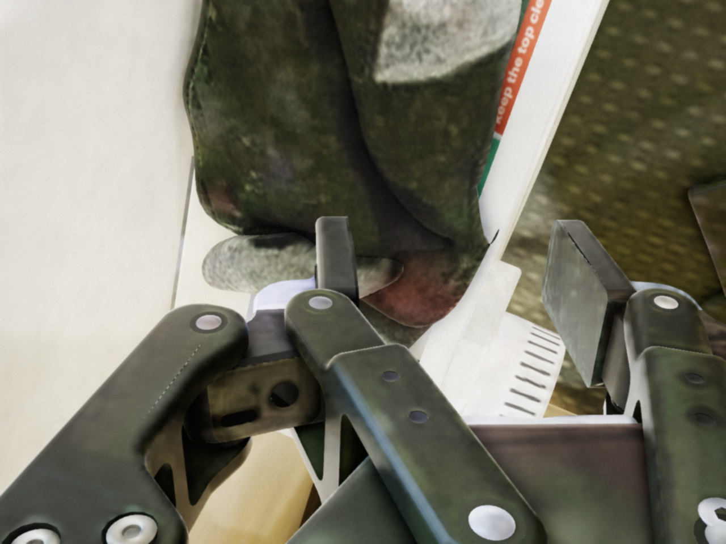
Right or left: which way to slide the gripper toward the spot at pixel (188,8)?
left
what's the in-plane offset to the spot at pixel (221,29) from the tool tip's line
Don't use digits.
six centimetres to the left and four centimetres up
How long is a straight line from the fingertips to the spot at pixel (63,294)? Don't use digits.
fourteen centimetres
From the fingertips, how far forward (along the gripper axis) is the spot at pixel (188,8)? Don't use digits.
eleven centimetres
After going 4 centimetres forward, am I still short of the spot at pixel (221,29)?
yes
